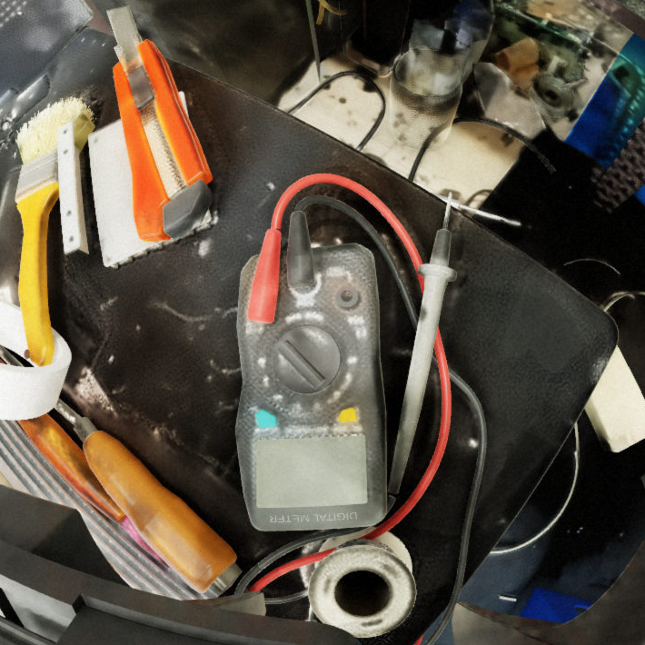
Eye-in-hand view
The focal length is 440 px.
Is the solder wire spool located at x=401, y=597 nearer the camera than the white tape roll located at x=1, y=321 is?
Yes.
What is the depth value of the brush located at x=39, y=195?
Approx. 0.218 metres.
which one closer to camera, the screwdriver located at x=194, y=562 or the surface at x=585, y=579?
The screwdriver located at x=194, y=562.
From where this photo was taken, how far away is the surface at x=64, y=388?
Approx. 0.220 metres.
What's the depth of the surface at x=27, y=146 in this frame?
Approx. 0.229 metres.
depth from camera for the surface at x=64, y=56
Approx. 0.267 metres.
